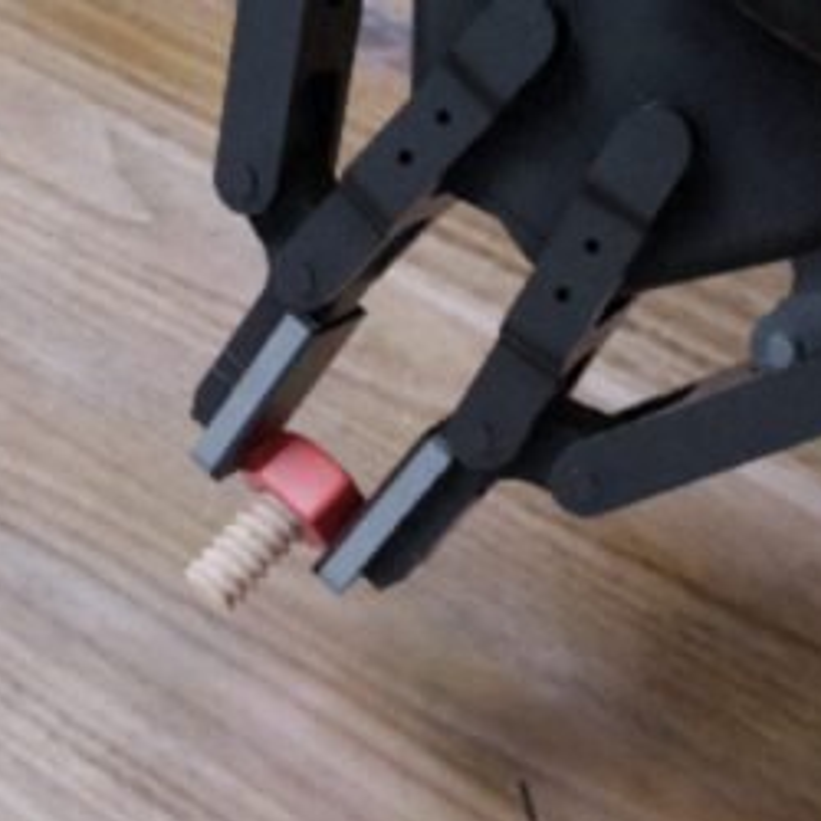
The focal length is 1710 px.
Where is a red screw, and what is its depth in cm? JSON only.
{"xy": [307, 494], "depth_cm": 31.0}
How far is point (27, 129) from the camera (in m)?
0.493
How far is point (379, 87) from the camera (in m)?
0.507
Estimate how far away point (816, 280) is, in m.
0.262
